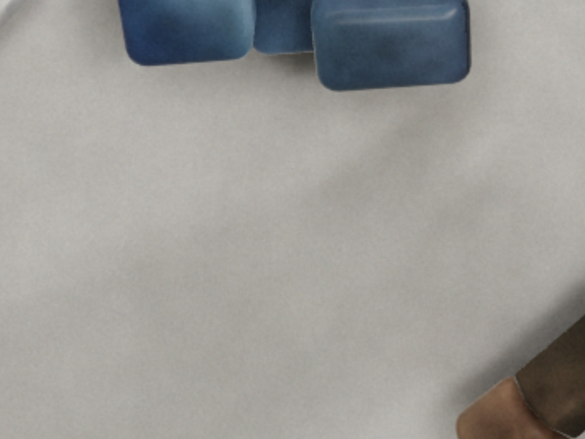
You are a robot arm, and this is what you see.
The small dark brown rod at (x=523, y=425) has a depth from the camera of 239 millimeters.
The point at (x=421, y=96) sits 226 millimeters from the camera.
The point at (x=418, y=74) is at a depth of 199 millimeters.
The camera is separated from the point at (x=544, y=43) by 221 millimeters.
